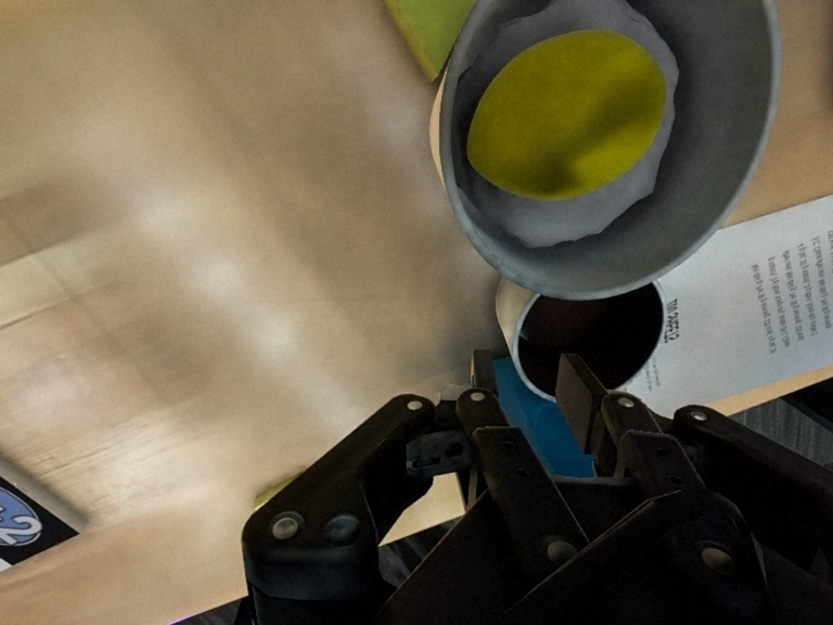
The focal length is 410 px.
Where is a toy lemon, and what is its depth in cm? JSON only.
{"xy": [585, 122], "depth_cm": 8.9}
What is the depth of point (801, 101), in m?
0.227
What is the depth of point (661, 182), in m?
0.143
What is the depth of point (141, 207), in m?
0.202
